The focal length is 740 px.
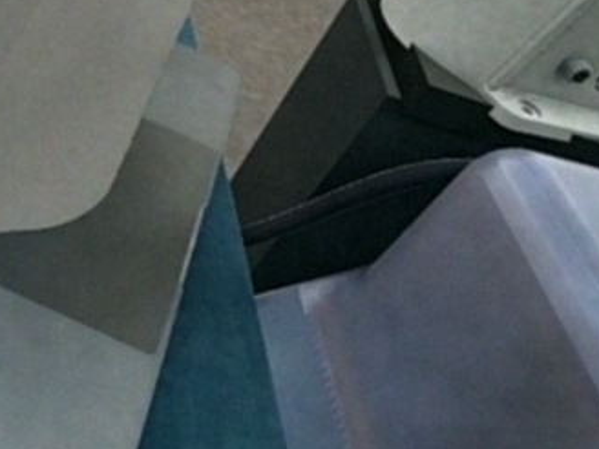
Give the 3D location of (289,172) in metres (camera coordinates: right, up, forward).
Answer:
(-0.015, 0.042, 0.630)

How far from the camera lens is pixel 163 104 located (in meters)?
0.375

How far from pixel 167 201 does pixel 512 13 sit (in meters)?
0.284

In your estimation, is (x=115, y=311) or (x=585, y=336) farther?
(x=585, y=336)

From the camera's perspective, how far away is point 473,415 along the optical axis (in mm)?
441

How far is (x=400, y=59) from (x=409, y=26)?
0.021 metres

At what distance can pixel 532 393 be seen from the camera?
41.4cm

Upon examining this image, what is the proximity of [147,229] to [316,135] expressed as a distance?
314mm

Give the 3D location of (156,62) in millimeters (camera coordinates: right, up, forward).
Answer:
(-31, 35, 158)

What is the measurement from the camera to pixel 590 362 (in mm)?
397

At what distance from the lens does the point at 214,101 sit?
400mm

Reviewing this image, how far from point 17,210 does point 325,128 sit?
0.483 metres

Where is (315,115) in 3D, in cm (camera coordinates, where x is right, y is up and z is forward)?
(0.4, 8.5, 61.9)

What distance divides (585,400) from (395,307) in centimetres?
14.3

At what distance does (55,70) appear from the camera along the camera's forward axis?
0.162m

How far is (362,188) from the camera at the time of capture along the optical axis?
539 mm

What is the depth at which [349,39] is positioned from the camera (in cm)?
60.6

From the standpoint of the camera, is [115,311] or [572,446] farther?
[572,446]

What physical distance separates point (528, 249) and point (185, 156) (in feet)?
0.636

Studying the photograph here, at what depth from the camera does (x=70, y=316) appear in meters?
0.256
